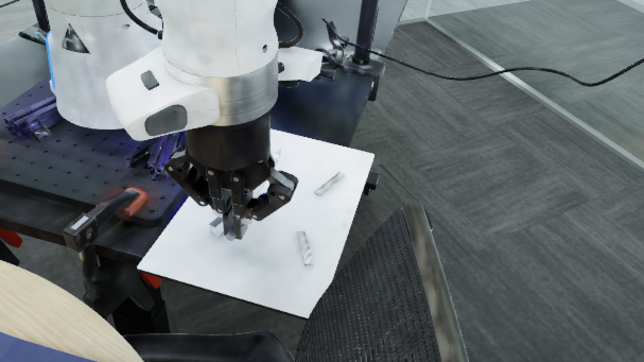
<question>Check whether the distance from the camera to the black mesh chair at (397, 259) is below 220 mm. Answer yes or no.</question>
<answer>no</answer>
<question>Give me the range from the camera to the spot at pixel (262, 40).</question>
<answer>around 387 mm</answer>
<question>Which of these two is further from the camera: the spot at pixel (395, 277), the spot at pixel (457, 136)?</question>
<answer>the spot at pixel (457, 136)</answer>
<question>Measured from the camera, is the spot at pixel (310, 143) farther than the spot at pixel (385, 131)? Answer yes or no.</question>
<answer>no</answer>
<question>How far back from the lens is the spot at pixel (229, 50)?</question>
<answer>around 374 mm</answer>
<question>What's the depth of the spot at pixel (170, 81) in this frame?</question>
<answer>around 398 mm</answer>
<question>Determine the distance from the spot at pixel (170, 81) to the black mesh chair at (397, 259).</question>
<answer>around 219 mm</answer>
